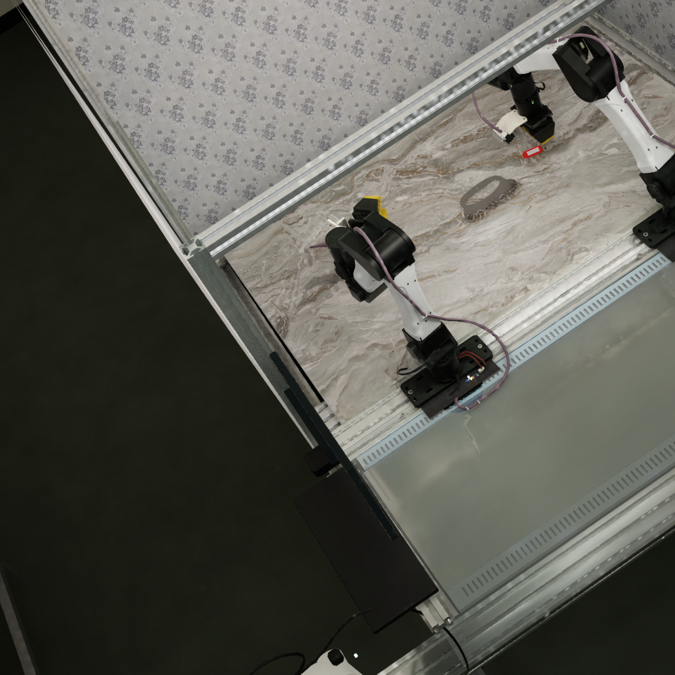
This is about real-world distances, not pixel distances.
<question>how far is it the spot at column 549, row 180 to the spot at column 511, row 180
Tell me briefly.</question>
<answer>Looks like 0.09 m.</answer>
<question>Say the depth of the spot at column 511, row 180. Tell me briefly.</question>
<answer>That's 2.56 m.</answer>
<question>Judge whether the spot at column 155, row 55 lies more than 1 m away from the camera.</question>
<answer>yep</answer>
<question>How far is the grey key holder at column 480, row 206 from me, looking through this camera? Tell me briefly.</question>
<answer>I'd say 2.54 m.</answer>
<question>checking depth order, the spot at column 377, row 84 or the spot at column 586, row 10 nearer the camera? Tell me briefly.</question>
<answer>The spot at column 586, row 10 sits closer.</answer>
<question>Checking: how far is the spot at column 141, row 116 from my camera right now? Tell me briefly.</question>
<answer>It's about 2.49 m away.</answer>
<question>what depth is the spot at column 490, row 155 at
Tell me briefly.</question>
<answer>Around 2.63 m.</answer>
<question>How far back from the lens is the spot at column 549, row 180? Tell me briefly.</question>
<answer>About 2.53 m from the camera.</answer>
